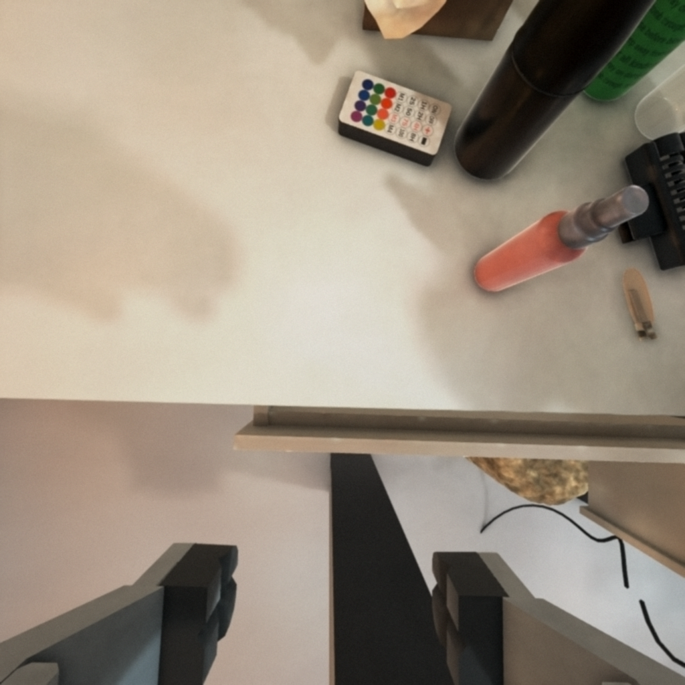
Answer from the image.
How far apart are the dark spray bottle at pixel x=574, y=27 and the white remote control at pixel x=388, y=113 in real space, point to point? (Unit: centimetres) 11.6 cm
Note to self: check how much farther the white remote control at pixel x=388, y=113 is from the camera than the dark spray bottle at pixel x=574, y=27. (Unit: centimetres) 8.7 cm
Who's closer to the camera, the pump bottle at pixel x=514, y=260 or the surface at x=472, y=283? the pump bottle at pixel x=514, y=260
What distance separates the small orange-brown hair clip at pixel x=637, y=283 from the camera? (Unit: centimetres) 24.3 cm
Estimate how far the surface at x=300, y=112 lies from the pump bottle at pixel x=514, y=260 in the physical scene. (Unit: centimetres) 19.9 cm
which is nearer, the surface at x=300, y=112 or the surface at x=213, y=564 the surface at x=213, y=564
Which one is farther, camera-wise: the surface at x=644, y=599 or the surface at x=283, y=342? the surface at x=644, y=599
How far is the surface at x=477, y=430 from where the picture was taken? (Unit: centimetres) 31.0 cm
